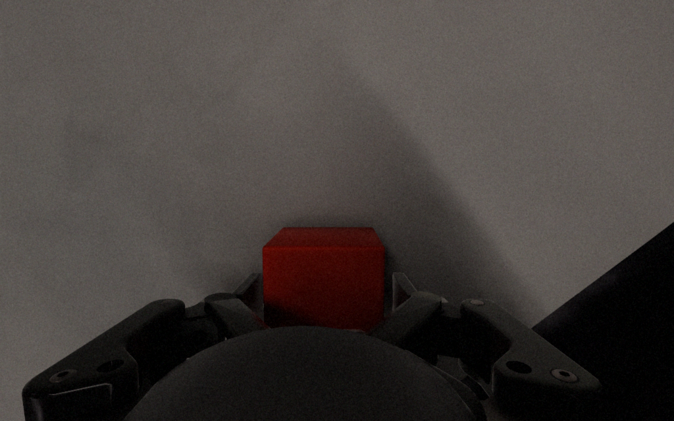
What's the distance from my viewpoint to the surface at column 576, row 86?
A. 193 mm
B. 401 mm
A

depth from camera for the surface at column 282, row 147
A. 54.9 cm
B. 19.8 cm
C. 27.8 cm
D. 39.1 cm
B

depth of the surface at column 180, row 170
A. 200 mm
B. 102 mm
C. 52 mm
A

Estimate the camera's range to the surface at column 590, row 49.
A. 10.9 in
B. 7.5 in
B

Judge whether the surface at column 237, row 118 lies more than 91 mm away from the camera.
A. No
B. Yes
B

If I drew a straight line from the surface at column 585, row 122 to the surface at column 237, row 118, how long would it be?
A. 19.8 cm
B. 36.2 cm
A

